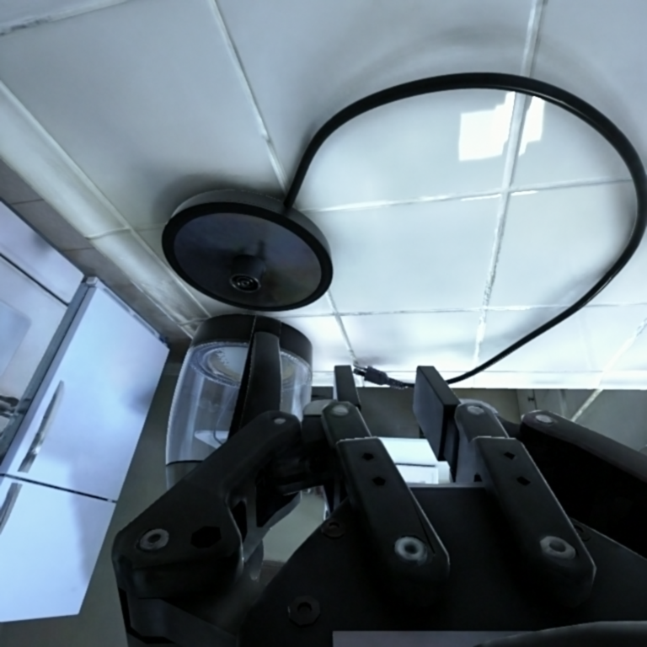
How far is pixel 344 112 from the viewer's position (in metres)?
0.23

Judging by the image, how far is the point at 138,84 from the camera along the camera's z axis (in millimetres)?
246

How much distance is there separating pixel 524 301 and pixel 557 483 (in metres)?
0.30

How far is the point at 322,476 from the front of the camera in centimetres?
12.2

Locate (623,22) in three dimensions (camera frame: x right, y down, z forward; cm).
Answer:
(14.2, -14.3, 19.4)

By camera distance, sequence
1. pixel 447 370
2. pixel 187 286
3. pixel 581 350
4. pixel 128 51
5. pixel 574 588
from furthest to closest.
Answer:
pixel 447 370, pixel 581 350, pixel 187 286, pixel 128 51, pixel 574 588

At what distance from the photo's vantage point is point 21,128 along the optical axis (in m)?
0.28

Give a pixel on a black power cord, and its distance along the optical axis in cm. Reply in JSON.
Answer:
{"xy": [526, 83], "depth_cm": 20.0}

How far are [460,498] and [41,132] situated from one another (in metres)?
0.34

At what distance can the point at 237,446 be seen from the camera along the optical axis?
0.347 ft

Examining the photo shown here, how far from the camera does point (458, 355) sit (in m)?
0.51

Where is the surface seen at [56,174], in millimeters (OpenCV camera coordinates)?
(-205, -114, 314)

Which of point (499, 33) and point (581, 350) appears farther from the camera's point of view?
point (581, 350)

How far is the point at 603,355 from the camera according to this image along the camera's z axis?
46.8cm

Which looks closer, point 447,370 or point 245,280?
point 245,280

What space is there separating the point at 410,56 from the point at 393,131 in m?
0.04

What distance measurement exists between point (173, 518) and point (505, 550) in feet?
0.21

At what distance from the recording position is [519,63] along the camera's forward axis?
0.21 metres
